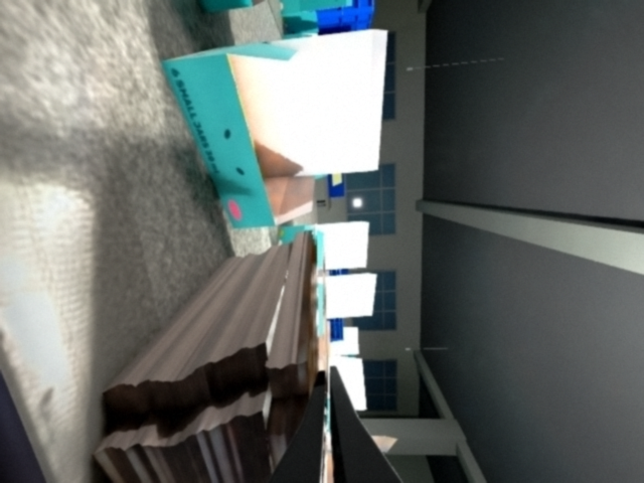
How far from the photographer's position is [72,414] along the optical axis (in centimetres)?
13.4

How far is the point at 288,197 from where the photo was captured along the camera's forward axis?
0.394 m

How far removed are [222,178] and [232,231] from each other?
0.082 m

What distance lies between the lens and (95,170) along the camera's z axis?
154 millimetres

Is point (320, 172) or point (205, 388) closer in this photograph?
point (205, 388)

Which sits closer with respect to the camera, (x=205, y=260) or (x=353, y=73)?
(x=205, y=260)

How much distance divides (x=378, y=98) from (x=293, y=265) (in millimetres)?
289

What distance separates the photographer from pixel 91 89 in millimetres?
154

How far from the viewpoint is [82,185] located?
5.72 inches

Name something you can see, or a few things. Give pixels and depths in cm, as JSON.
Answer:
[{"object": "teal box", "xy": [334, 104], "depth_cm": 36.6}]

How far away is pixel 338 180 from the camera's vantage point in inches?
37.48

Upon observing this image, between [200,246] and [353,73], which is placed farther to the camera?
[353,73]

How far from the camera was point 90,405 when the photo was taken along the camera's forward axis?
14.3 centimetres

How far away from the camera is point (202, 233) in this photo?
0.269 metres

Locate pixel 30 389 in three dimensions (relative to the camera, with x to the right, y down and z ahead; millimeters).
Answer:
(-141, 72, 117)

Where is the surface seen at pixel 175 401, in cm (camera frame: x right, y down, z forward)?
(-9.1, 10.0, 15.0)

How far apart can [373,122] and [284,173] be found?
6.95 inches

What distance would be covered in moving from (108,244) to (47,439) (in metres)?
0.106
